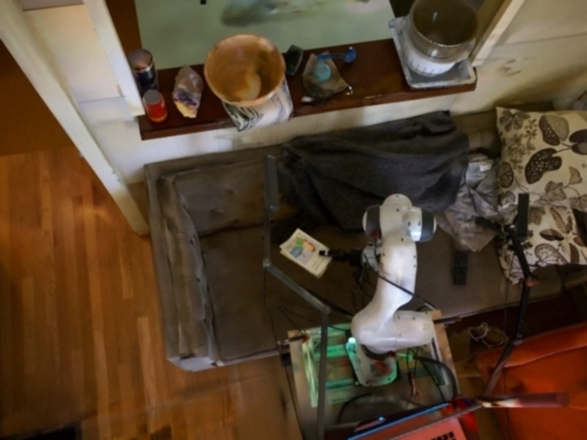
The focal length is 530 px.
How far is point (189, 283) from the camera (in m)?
2.044
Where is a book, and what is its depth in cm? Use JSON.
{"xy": [299, 253], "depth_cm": 216.5}
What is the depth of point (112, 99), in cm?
177.5
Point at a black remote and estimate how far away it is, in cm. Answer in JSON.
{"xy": [459, 265], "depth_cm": 239.1}
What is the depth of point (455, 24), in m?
1.949
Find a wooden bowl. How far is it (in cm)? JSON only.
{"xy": [246, 85], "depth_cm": 194.1}
